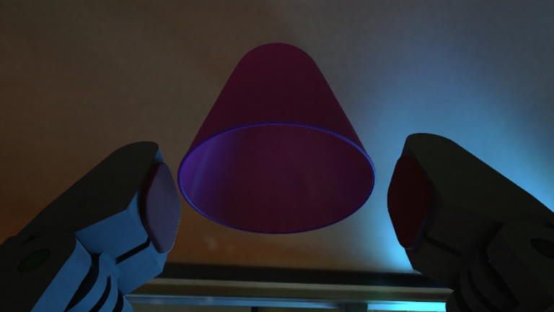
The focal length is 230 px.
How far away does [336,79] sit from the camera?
0.487 ft

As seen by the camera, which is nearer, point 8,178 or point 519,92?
point 519,92

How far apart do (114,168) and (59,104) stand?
0.423 feet

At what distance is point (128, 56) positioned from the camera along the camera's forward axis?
13.8cm

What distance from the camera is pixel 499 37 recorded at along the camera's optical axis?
129mm

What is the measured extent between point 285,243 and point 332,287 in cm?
18.0

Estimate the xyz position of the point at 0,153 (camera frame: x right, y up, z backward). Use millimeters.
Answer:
(-245, 2, -202)

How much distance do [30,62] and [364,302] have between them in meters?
0.566

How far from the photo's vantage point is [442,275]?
7.8 centimetres

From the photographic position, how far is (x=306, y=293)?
441mm

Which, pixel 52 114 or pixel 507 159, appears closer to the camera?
pixel 52 114

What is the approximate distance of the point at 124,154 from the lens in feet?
0.308

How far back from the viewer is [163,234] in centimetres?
8.5

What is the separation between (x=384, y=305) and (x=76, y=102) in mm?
584

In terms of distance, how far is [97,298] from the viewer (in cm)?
6.1

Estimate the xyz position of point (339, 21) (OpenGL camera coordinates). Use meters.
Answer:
(0.034, 0.073, -0.123)

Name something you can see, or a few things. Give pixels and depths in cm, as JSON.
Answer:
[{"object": "purple plastic cup", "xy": [279, 170], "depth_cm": 14.5}]

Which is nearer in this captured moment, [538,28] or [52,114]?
[538,28]
